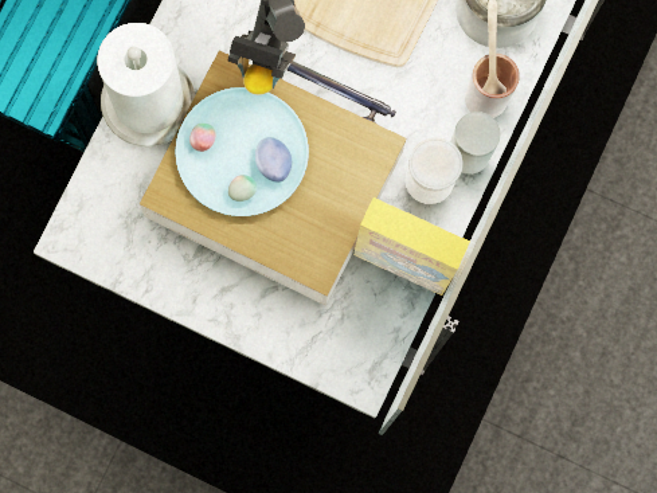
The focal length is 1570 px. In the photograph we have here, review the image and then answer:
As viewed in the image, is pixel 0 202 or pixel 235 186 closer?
pixel 235 186

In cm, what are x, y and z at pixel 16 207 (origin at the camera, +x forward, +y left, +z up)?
(378.5, 75.7, 9.4)

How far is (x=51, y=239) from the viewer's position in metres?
3.065

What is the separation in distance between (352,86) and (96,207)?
564mm

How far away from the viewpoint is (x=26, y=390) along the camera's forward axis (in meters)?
3.702

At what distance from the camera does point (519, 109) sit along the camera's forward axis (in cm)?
313.8

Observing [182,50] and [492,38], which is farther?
[182,50]

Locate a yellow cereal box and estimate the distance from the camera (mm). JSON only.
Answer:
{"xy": [433, 255], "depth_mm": 2781}

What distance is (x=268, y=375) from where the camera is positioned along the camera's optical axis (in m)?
3.724

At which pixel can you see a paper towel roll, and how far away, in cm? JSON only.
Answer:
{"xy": [143, 101], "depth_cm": 287.1}

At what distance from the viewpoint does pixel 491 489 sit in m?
3.691

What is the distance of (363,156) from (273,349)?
41.0 cm

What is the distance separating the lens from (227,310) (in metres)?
3.047

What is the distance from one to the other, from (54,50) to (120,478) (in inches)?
41.56

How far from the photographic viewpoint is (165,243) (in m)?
3.069

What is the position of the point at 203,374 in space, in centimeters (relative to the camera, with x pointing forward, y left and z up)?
(372.1, 29.5, -30.2)

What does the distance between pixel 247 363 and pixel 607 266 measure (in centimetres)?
88.5

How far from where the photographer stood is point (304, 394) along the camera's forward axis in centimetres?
371.8

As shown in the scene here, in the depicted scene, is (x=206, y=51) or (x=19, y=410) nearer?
(x=206, y=51)
